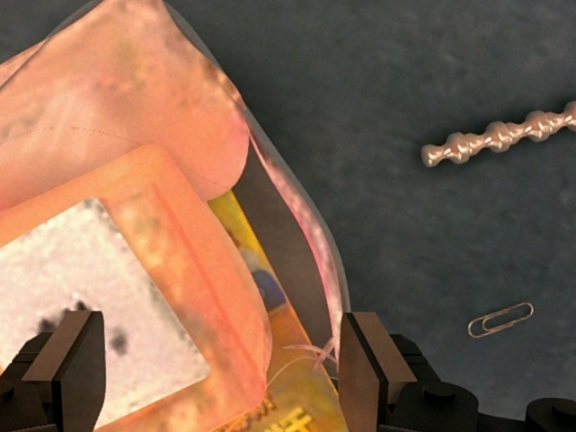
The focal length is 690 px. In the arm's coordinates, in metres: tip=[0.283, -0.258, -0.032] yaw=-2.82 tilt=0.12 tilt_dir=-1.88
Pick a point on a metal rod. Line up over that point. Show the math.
Metal rod: at (470, 142)
Spot straight below the gripper: (213, 311)
Offset right in the picture: about 0.099 m
Offset up in the picture: about 0.046 m
Picture right, in the arm's axes = (cos(yaw), sin(yaw)) = (cos(-2.82), sin(-2.82)) = (-0.949, -0.316)
Picture up, in the arm's axes = (-sin(yaw), cos(yaw)) = (0.316, -0.949)
Move = offset right * picture right + offset up * picture up = 0.099 * (-0.949, -0.316) + 0.046 * (0.316, -0.949) = (-0.079, -0.075) m
New position = tip + move = (0.283, -0.258) + (-0.079, -0.075) = (0.204, -0.333) m
Length of the move = sqrt((-0.079)^2 + (-0.075)^2) = 0.109 m
Lined up before the move (within 0.02 m)? 0.109 >= 0.02, so no
